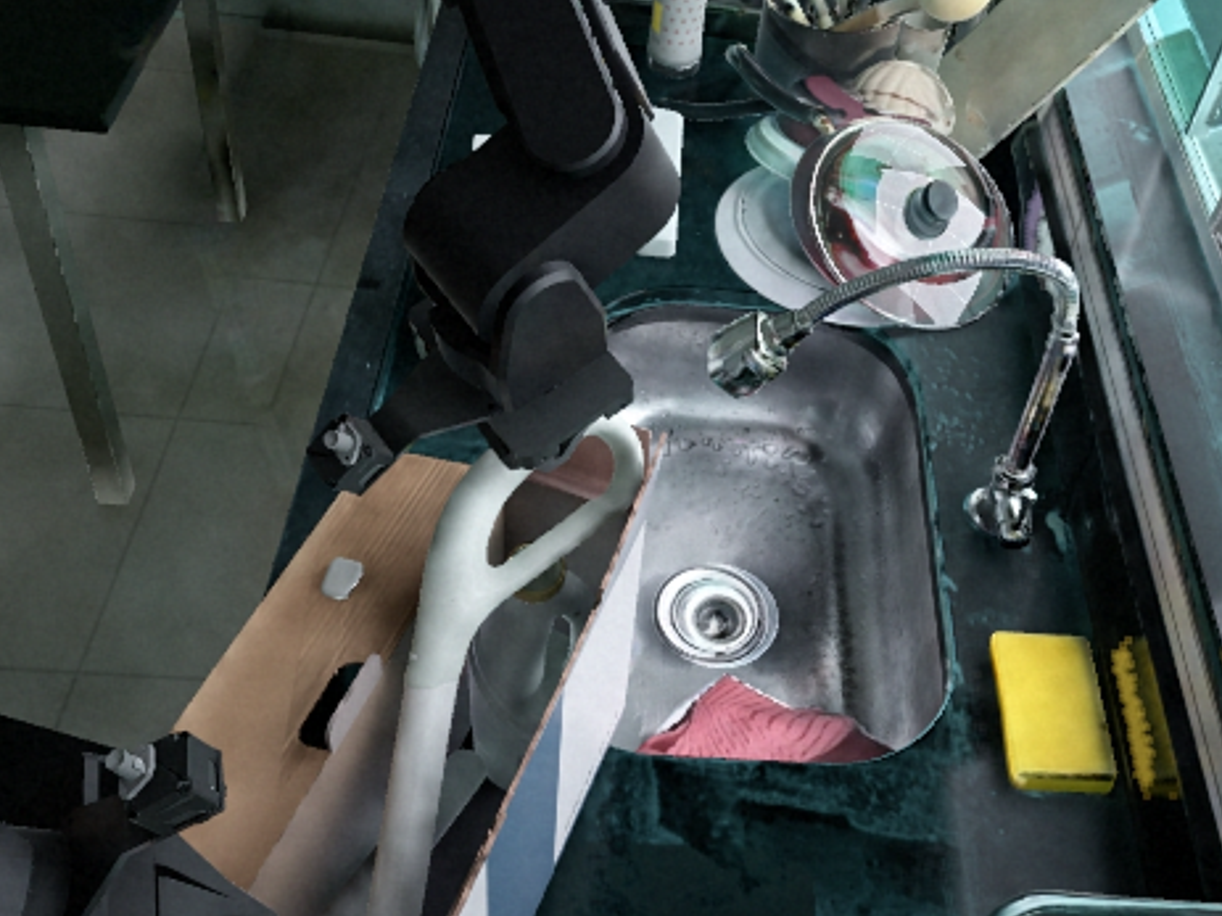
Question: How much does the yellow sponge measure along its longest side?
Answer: Best guess, 11.2 centimeters.

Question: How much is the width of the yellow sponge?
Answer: Best guess: 7.6 centimeters.

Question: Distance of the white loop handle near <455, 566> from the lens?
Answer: Depth: 70.8 centimeters.

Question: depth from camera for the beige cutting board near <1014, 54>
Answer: Maybe 140.2 centimeters.

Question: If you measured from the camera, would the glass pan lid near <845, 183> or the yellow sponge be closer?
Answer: It's the yellow sponge.

